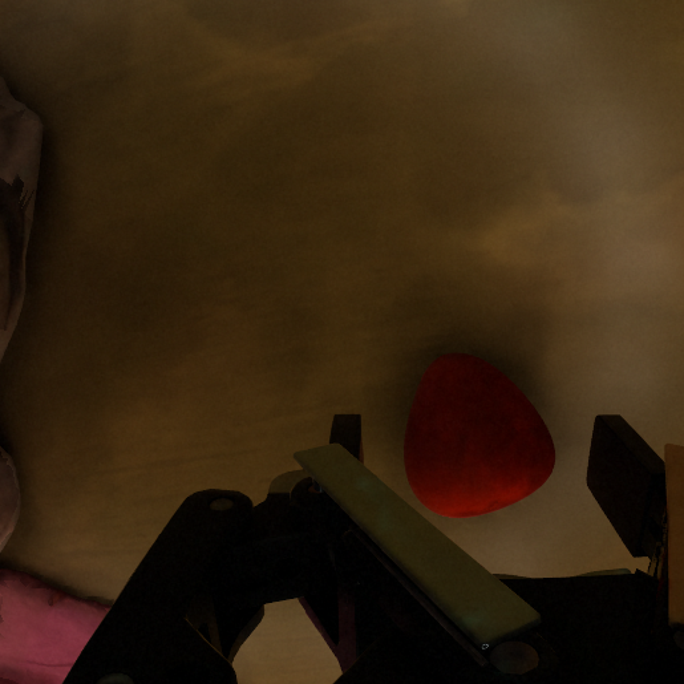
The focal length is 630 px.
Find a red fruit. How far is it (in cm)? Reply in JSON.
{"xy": [492, 458], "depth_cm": 16.0}
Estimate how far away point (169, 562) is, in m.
0.097
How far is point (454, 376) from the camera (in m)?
0.168
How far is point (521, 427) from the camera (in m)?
0.163
